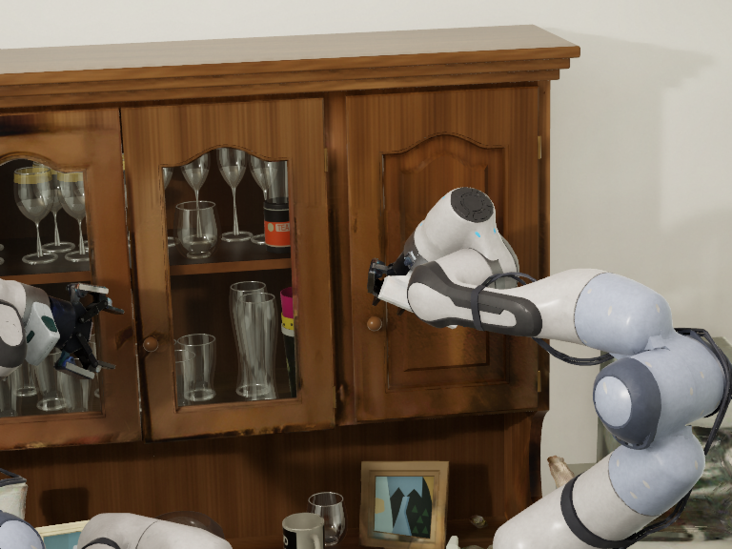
(1) From the viewpoint of this shot, is the glass door at column 240, row 229 under 4 m away?
(1) Yes
(2) No
Solution: 1
(2) I'm wondering how far the point at column 529, row 127 is from the glass door at column 240, row 229.
(1) 0.33 m
(2) 0.52 m
Solution: 2
(3) At what distance from the camera does the point at column 132, row 182 appear?
(1) 1.64 m
(2) 2.62 m
(3) 1.03 m
(4) 4.17 m
Solution: 2
(4) Can you tell me whether the point at column 410, row 377 or the point at column 666, row 477 is closer to the camera?
(1) the point at column 666, row 477
(2) the point at column 410, row 377
Solution: 1
(5) Roughly how far is the point at column 431, row 472 from the point at column 410, row 377 in the actual scene?
(1) 0.05 m
(2) 0.09 m
(3) 0.33 m
(4) 0.18 m
Solution: 3
(6) What's the distance to the point at column 529, row 127 from the camera position?
(1) 1.44 m
(2) 0.77 m
(3) 2.68 m
Solution: 3
